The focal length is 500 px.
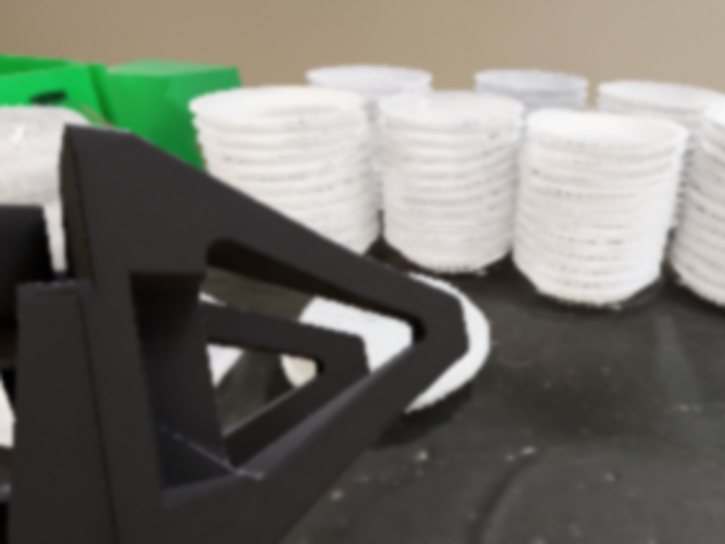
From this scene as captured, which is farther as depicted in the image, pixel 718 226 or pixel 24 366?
pixel 718 226

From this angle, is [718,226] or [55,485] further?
[718,226]

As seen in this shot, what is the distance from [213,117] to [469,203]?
0.829 feet

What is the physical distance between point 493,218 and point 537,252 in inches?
2.80

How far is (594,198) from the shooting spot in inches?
17.26

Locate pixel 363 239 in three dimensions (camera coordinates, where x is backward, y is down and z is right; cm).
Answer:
(-62.0, -3.8, 1.8)

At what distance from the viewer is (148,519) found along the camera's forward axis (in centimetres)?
7.0

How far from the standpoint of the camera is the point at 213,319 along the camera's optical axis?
154 mm

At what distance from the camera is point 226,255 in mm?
95

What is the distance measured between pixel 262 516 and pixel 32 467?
0.090 ft

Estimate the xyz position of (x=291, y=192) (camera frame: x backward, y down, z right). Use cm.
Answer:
(-55.7, -7.8, -5.3)

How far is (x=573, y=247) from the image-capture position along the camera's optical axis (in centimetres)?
46.4

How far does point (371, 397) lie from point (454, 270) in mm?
506

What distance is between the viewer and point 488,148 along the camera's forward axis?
53.5 cm

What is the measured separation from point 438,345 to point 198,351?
50mm

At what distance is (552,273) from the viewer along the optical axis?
484mm

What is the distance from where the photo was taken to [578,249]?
469mm

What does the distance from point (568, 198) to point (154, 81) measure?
1.989ft

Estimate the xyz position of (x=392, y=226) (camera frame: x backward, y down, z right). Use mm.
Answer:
(-600, -52, 49)

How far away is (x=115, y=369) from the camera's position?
0.240 ft
